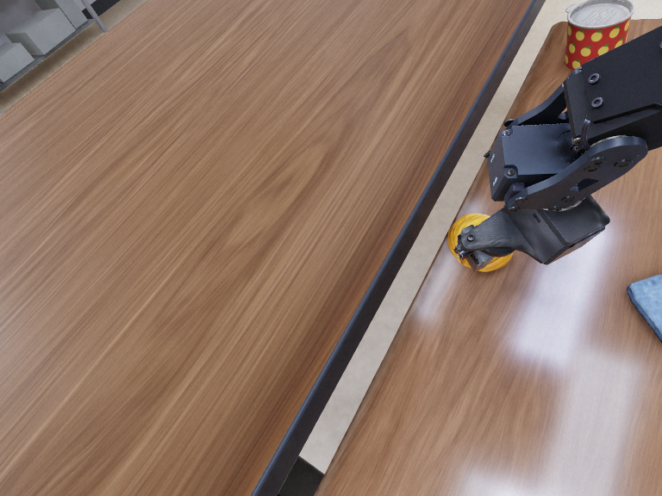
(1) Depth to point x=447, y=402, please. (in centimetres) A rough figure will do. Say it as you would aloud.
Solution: Thirty-four centimetres
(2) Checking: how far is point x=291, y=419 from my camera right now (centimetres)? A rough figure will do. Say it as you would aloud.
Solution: Twenty-five centimetres
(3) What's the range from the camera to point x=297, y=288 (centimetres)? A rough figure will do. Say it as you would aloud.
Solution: Thirty-one centimetres
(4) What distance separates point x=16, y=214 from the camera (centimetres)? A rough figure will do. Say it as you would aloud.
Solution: Forty-nine centimetres
